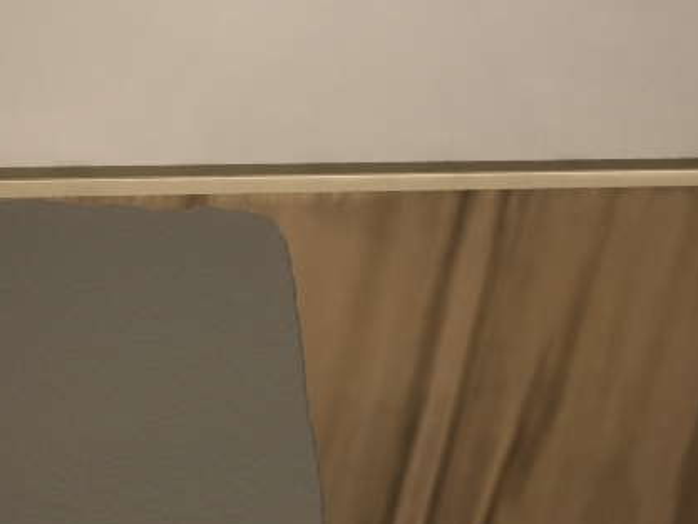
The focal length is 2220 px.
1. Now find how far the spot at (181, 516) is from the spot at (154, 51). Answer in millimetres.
~396 mm.
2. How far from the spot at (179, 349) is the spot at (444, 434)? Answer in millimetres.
~493 mm.
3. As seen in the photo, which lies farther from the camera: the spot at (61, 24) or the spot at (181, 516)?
The spot at (61, 24).
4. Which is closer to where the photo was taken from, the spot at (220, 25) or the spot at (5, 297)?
The spot at (5, 297).
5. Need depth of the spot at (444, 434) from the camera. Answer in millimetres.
~756 mm.
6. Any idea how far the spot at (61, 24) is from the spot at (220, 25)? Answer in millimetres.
~45 mm.
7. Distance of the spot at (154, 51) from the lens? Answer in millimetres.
~628 mm.
